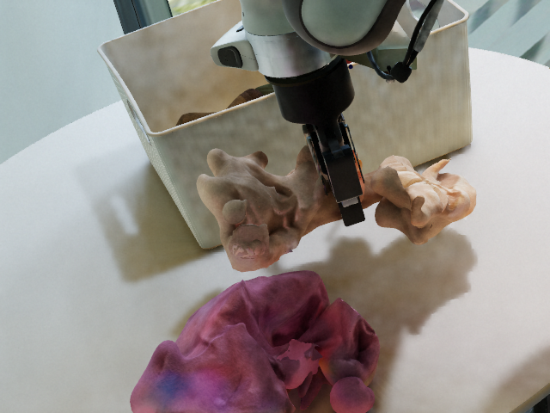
depth of the surface at [181, 397]: 1.4 m
range to the surface at [149, 42]: 1.9 m
the surface at [345, 193] z-depth: 1.5 m
